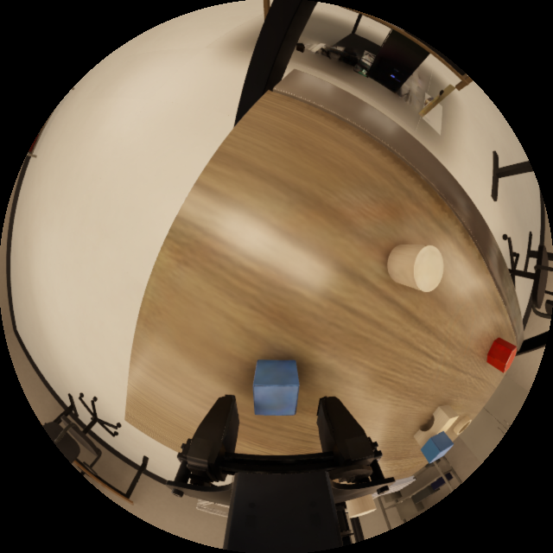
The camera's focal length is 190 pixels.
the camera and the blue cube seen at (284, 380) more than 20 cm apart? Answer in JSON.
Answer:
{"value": false}
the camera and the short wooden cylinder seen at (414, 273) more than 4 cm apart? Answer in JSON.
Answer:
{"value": true}
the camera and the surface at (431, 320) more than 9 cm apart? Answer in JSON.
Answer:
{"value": true}
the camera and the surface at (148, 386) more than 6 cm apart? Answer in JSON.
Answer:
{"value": true}
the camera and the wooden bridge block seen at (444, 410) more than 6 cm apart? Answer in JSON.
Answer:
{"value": true}
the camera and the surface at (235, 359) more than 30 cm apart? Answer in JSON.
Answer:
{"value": false}
